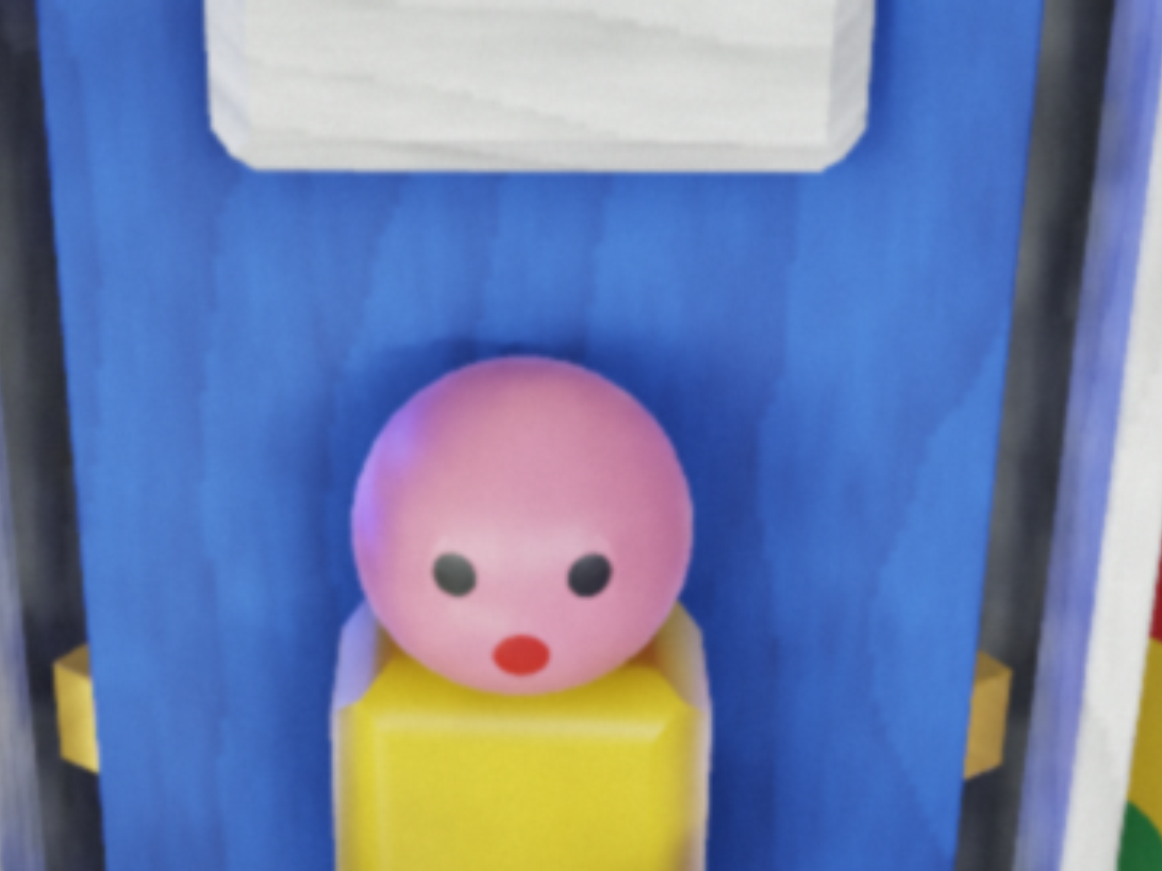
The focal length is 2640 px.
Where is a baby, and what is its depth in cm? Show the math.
Position in the image: (483, 658)
Edges: (332, 764), (708, 764)
Span in the image = 708 - 332 = 376 px
Actual span ~ 1.8 cm
Distance from the camera = focal length * actual span / span in the image = 2640 * 1.8 / 376 = 12.6 cm
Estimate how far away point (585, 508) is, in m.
0.116
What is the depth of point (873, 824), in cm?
14.1
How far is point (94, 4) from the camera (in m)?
0.121
